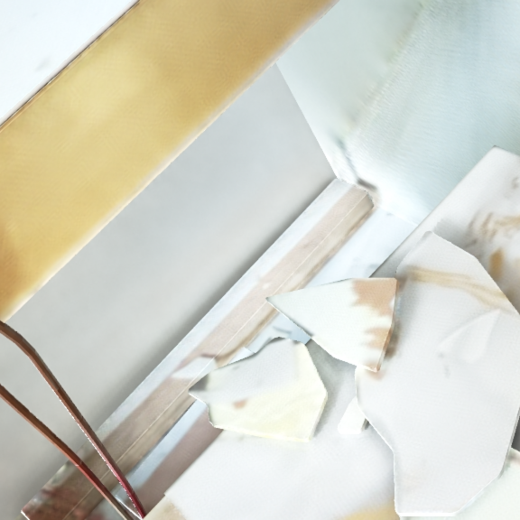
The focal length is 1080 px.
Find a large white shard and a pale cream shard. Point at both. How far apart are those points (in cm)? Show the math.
Large white shard: at (452, 397), depth ~ 35.5 cm
Pale cream shard: at (266, 409), depth ~ 38.7 cm
Difference across the image ~ 6.2 cm
Depth difference = 38.7 - 35.5 = 3.2 cm
Straight-line distance = sqrt(difference across the image**2 + depth difference**2) = sqrt(6.2**2 + 3.2**2) = 7.0 cm
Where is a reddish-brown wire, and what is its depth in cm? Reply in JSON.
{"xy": [51, 382], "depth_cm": 37.4}
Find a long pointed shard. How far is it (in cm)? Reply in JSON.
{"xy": [340, 324], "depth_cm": 39.6}
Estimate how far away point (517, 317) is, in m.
0.367
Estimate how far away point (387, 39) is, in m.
0.609
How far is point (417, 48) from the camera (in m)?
0.591
